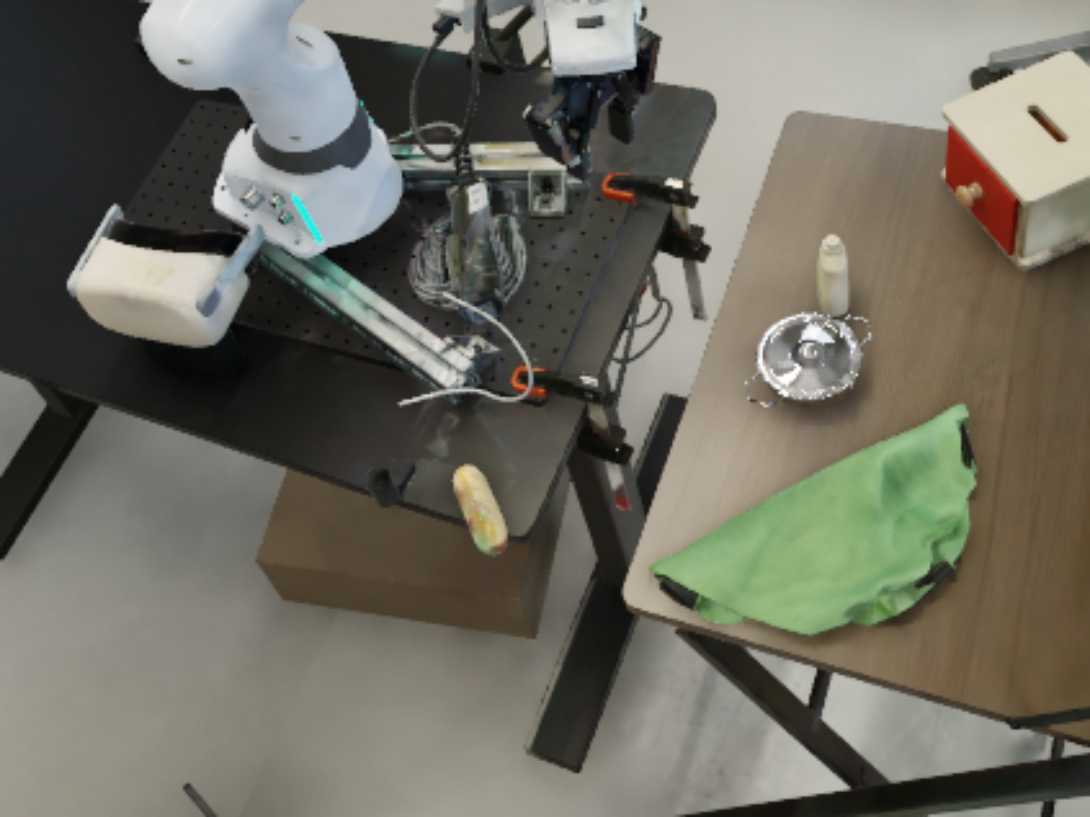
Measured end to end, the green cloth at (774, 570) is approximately 0.28 m.
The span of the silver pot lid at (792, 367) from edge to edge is 0.10 m.
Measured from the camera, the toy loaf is 1.42 m away.
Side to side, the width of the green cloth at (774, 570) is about 0.15 m.
